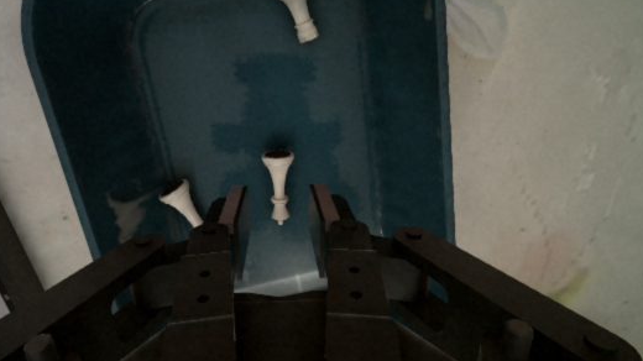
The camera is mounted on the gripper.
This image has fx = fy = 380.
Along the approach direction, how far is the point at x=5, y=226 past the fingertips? 6.6 cm
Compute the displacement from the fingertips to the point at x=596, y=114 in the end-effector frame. right 19.0 cm, up 2.5 cm and forward 7.9 cm
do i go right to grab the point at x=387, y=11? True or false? true
